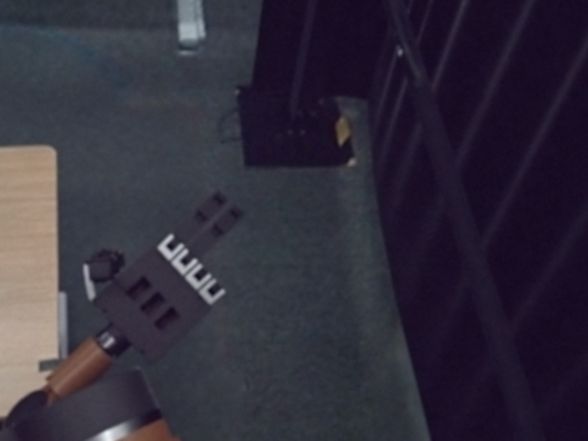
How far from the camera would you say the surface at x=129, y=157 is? Looks like 2.73 m.
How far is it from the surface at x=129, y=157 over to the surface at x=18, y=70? Looks like 0.48 m.
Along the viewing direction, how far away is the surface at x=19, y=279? Somewhere near 1.76 m.
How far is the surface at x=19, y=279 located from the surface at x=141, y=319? Roughly 0.55 m.
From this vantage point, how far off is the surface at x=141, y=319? Depth: 1.31 m.
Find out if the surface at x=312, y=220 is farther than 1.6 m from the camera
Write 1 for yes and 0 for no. 1
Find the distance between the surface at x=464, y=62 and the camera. It's roughly 1.92 m from the lens.
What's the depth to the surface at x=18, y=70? 2.86 m from the camera.
